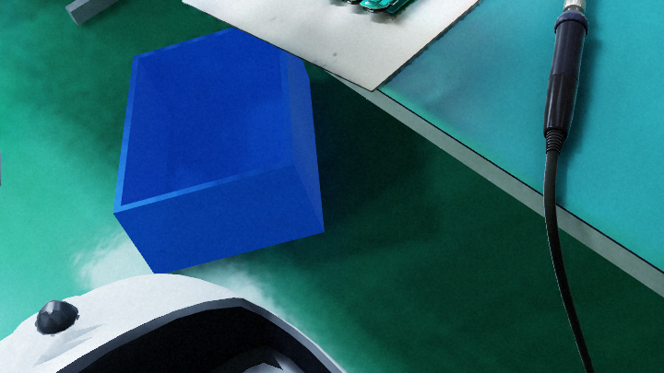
The camera is separated from the black handled soldering iron at x=575, y=20 by 0.51 metres.
The straight-line distance between point x=572, y=221 and point x=622, y=337 is 0.85 metres.
In this photo, of point x=622, y=337 and point x=572, y=221, the one closer to the camera is point x=572, y=221.
Depth-wise, of point x=143, y=5 and point x=29, y=285, the nearer is point x=29, y=285.
